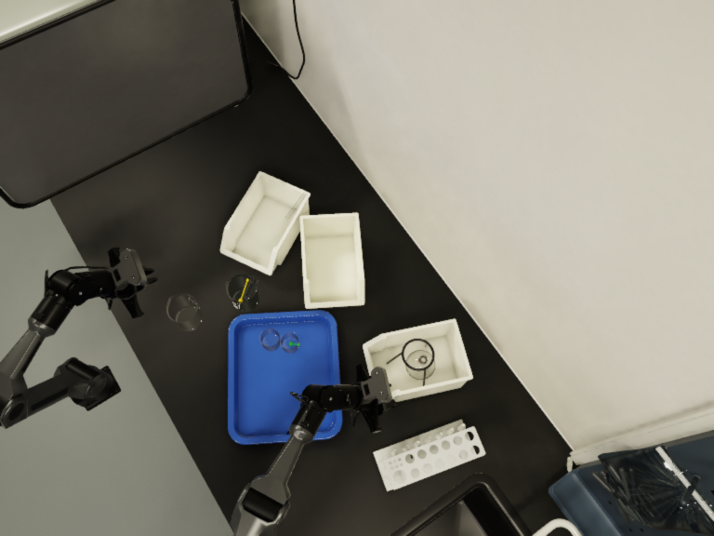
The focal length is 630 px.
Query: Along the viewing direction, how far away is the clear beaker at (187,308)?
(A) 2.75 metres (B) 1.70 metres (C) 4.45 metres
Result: B
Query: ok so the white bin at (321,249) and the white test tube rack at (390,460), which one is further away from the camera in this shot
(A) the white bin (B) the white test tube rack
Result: A
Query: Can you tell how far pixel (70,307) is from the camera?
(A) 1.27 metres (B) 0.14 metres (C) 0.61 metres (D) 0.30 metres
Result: A
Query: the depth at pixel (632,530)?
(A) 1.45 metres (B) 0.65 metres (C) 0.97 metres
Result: A
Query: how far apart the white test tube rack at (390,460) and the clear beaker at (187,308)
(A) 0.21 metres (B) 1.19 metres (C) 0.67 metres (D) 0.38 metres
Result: C
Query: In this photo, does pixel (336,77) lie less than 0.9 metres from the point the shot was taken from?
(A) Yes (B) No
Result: B
